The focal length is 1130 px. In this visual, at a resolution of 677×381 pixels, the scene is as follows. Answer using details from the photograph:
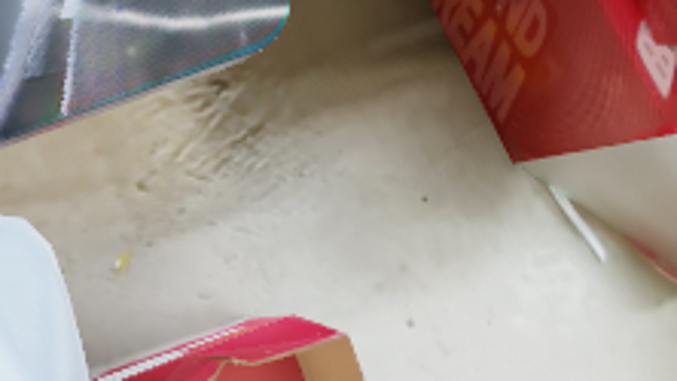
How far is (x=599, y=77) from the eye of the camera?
117.2 cm

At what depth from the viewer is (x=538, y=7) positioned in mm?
1192

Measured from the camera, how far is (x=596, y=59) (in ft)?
3.818

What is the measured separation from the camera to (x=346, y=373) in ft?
3.298

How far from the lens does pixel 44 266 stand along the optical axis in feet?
0.620

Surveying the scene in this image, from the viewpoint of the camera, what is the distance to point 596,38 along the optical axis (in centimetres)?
115.1
